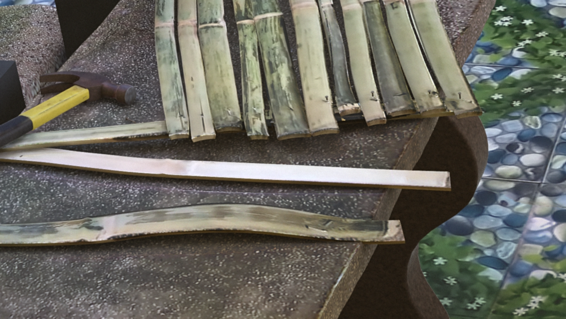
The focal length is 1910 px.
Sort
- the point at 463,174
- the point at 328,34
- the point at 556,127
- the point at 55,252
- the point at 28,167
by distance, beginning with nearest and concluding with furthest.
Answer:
the point at 55,252 < the point at 28,167 < the point at 328,34 < the point at 463,174 < the point at 556,127

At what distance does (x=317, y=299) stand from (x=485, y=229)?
1.182m

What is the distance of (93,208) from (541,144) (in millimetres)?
1311

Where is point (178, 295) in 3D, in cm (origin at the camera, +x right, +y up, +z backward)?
(-11.4, -14.8, -209.0)

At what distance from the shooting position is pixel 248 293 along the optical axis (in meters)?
2.072

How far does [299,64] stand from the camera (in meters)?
2.426

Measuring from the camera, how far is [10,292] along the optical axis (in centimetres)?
213.0

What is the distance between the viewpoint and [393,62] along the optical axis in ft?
7.929

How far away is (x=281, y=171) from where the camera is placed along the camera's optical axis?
2.259 meters

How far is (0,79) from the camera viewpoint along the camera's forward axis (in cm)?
256.7

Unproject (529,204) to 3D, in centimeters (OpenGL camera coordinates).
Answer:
(41.6, -7.6, -323.2)

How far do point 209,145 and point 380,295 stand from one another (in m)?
0.599

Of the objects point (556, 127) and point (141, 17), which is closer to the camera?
point (141, 17)

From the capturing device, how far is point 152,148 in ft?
7.753

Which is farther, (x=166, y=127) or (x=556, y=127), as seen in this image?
(x=556, y=127)

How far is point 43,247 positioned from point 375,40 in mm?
542

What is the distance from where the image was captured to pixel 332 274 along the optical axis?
2076mm
